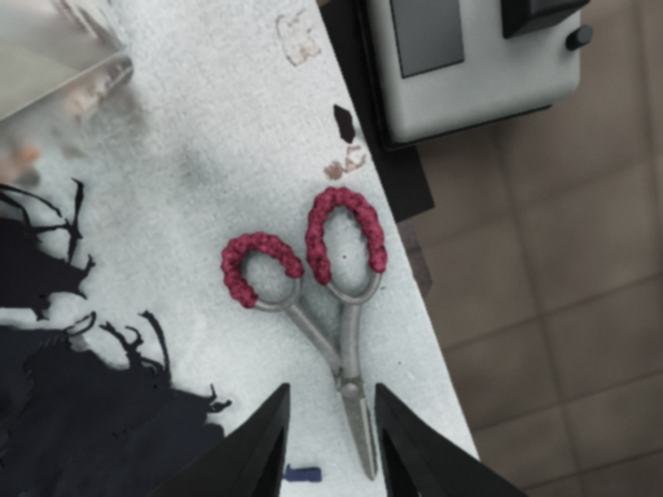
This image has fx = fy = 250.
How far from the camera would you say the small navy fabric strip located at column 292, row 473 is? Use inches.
7.3 inches
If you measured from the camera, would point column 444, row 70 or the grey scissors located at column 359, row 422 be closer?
the grey scissors located at column 359, row 422
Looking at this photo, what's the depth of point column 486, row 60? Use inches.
23.4 inches
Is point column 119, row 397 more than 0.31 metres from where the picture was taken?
no
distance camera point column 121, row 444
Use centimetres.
15.4 centimetres
